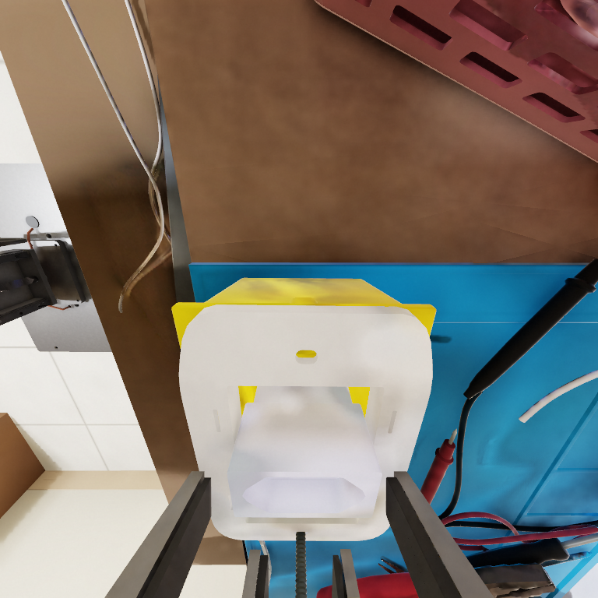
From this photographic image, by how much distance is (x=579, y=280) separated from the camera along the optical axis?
9.9 centimetres

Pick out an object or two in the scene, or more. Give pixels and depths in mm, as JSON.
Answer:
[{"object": "red test probe", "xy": [441, 466], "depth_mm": 144}, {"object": "yellow wall box", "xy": [311, 290], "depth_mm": 84}, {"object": "long metal screw", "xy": [300, 585], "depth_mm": 78}, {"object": "black test probe", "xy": [511, 353], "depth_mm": 112}]

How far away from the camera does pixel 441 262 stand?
106mm

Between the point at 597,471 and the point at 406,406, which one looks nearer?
the point at 406,406

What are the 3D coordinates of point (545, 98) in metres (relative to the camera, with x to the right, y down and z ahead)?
(0.086, -0.070, 0.081)

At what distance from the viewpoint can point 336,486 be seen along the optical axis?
7.6cm

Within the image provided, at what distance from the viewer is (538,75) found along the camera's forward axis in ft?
0.20

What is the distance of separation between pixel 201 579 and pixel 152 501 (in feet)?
1.67

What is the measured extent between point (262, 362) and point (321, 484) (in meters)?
0.05

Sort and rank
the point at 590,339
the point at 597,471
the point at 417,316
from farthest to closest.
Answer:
the point at 597,471
the point at 590,339
the point at 417,316

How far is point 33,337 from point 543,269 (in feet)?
3.54

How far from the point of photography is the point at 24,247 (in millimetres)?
573

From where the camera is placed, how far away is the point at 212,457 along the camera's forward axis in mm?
72

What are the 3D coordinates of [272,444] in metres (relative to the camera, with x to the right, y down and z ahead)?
(-0.008, 0.043, 0.069)

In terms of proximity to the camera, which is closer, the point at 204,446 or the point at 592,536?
the point at 204,446

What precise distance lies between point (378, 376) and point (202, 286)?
0.08 m

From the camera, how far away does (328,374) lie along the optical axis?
6.0 centimetres

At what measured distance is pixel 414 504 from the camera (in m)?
0.06
